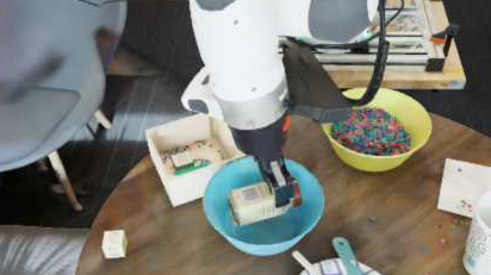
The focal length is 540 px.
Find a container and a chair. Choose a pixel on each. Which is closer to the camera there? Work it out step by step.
Container: pixel (249, 205), depth ≈ 77.5 cm
Chair: pixel (56, 48), depth ≈ 225.1 cm
Comparison: 77.5 < 225.1
Closer: container
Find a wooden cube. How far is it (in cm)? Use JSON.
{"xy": [115, 248], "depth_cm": 80.3}
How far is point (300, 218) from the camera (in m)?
0.84
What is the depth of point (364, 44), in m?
1.31
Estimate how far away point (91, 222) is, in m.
2.24
